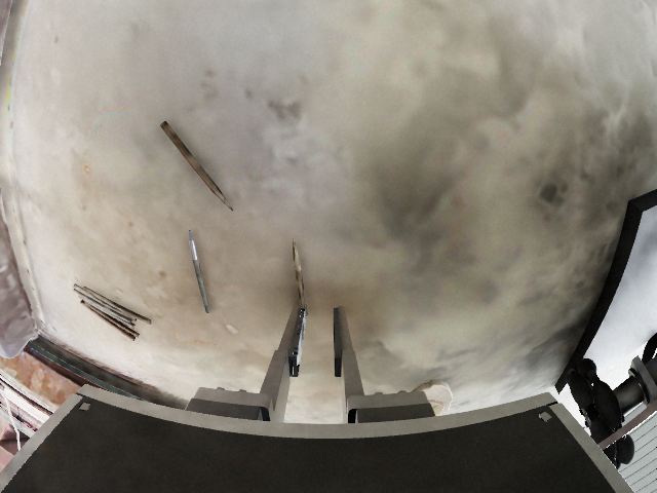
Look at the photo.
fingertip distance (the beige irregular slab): 21.6 cm
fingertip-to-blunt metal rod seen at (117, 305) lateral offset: 18.1 cm left
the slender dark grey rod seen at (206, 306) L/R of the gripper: left
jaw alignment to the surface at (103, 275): 18.3 cm left, 1.4 cm up
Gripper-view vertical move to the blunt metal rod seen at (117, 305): down
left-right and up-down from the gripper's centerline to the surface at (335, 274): 1.1 cm right, 2.0 cm up
